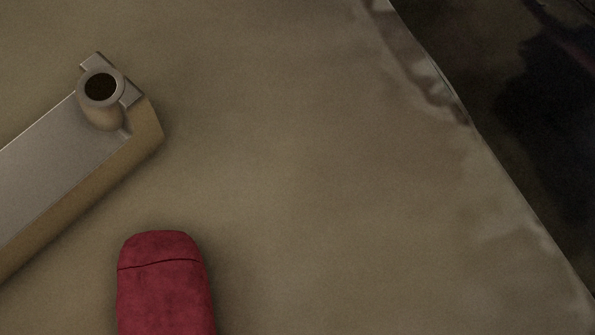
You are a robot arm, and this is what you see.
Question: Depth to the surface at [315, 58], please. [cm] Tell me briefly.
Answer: It's about 25.0 centimeters away.

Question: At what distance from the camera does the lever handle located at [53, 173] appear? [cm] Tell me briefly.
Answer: The lever handle located at [53, 173] sits about 21.2 centimeters away.

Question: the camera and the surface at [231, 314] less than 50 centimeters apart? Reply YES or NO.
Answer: YES

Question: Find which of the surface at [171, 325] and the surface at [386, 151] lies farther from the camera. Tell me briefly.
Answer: The surface at [386, 151] is further.

